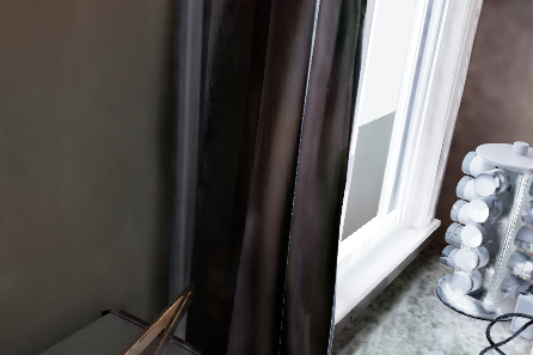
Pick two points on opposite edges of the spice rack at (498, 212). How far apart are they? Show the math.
Actual size ≈ 37.0 cm
Edges: (469, 316), (526, 143)
Size in the image = √((526 - 469)² + (316 - 143)²) = 182 px
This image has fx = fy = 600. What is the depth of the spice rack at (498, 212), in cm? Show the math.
Depth = focal length × actual size / size in the image = 600 × 37.0 / 182 = 122.0 cm
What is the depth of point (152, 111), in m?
0.568
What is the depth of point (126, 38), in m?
0.513
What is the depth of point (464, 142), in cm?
149.4
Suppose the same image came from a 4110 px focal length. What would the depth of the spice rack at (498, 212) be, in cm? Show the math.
Depth = focal length × actual size / size in the image = 4110 × 37.0 / 182 = 835.5 cm
